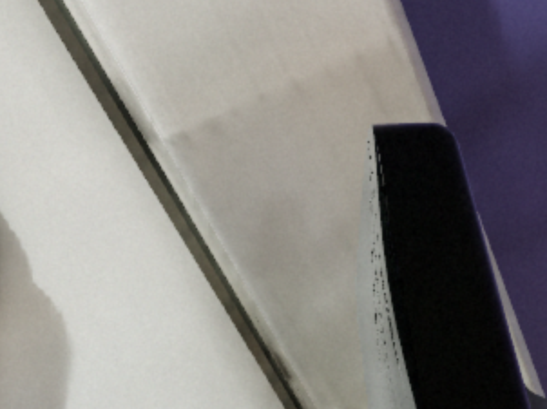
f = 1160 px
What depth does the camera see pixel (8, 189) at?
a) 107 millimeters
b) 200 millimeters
b
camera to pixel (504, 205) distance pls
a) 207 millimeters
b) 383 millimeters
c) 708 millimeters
a
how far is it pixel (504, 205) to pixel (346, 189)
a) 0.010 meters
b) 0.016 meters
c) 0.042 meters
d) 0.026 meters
c
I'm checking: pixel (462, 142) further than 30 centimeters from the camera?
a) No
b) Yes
a
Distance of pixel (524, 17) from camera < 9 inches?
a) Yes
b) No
a
